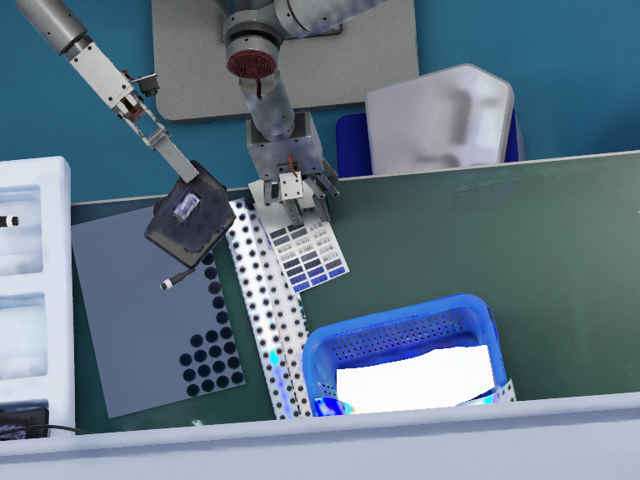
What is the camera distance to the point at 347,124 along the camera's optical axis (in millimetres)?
3371

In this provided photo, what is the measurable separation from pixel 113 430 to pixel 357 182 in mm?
460

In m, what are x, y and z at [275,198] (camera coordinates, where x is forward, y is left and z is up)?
(2.912, 0.058, 0.053)

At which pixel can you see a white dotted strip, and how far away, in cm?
[277, 372], 295.1 cm

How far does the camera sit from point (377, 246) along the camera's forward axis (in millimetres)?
2964

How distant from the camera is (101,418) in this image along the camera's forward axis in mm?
2980

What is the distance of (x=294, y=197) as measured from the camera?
2835 mm

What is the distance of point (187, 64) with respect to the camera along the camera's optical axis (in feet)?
11.79

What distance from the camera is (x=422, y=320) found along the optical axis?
2855 mm

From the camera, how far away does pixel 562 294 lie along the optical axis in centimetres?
291.3

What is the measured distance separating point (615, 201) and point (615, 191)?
1.3 centimetres

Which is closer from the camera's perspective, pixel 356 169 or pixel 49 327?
pixel 49 327

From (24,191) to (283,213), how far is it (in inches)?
13.84

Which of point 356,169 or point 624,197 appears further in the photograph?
point 356,169

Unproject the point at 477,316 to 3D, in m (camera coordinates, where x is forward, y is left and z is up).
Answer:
(2.847, -0.200, -0.096)

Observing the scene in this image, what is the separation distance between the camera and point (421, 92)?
330.5cm

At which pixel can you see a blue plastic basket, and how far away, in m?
(474, 320), 2.867 m

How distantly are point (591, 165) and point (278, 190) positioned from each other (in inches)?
16.12
